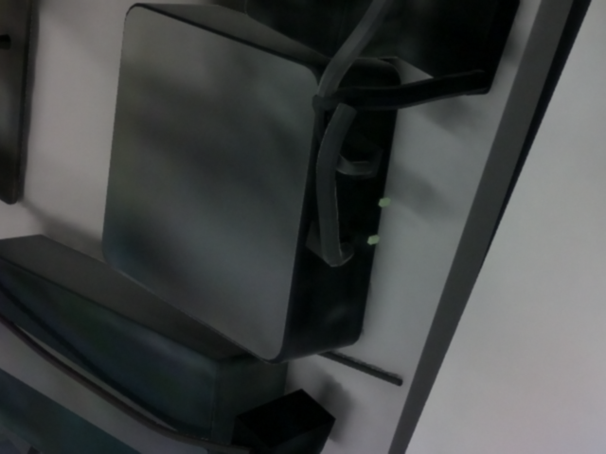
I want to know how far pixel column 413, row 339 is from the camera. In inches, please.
23.4
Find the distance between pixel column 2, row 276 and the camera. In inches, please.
29.4
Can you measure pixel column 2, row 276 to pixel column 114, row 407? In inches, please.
4.8
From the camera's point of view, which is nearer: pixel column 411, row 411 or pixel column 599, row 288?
pixel column 599, row 288
